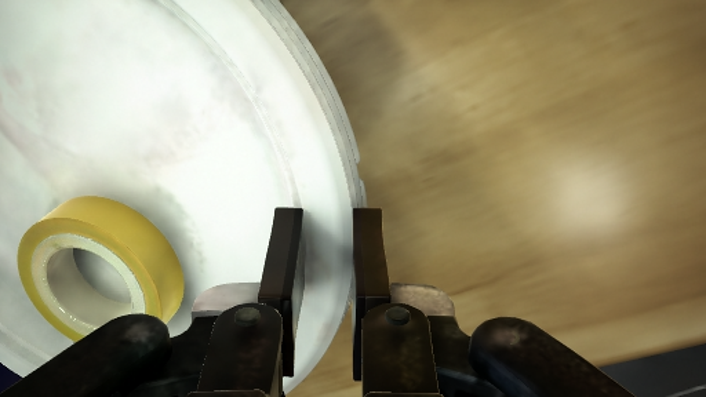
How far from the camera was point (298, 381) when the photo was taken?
0.633 ft

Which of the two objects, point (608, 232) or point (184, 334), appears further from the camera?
point (608, 232)

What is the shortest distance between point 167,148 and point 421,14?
8.4 cm

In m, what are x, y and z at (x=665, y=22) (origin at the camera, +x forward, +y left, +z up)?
(0.195, -0.084, 0.047)

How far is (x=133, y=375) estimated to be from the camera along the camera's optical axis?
0.384 ft

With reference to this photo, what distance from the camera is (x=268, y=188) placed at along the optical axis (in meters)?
0.18

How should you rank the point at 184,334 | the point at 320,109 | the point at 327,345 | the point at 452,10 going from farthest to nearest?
the point at 452,10 → the point at 327,345 → the point at 320,109 → the point at 184,334

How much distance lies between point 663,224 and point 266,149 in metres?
0.13

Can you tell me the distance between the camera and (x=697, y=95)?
202 mm

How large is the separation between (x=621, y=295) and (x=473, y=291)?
1.92 inches

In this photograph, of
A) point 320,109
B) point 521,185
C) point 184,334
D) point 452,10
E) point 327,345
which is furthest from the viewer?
point 521,185

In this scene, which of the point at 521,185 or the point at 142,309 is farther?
the point at 521,185

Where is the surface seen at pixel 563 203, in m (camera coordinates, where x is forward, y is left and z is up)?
(0.230, -0.067, -0.002)

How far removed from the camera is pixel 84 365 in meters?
0.12

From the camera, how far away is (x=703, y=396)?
4.466 feet

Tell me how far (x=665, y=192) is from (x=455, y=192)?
2.50 inches

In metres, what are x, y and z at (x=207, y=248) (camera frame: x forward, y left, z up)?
(0.197, 0.040, -0.014)

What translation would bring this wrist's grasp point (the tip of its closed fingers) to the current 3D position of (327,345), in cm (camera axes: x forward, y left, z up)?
(1.2, 0.1, -2.7)

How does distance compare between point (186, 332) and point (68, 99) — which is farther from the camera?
point (68, 99)

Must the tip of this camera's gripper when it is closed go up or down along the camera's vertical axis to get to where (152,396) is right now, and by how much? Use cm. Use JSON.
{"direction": "down", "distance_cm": 2.3}

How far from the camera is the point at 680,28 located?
0.20 metres

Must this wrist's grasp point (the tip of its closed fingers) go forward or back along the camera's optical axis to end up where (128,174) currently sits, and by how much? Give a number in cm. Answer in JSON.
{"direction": "forward", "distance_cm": 2.1}

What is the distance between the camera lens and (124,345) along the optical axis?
4.71 inches

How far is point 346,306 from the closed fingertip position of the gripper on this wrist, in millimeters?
19

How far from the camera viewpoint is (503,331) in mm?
123

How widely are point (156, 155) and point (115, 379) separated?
0.278ft
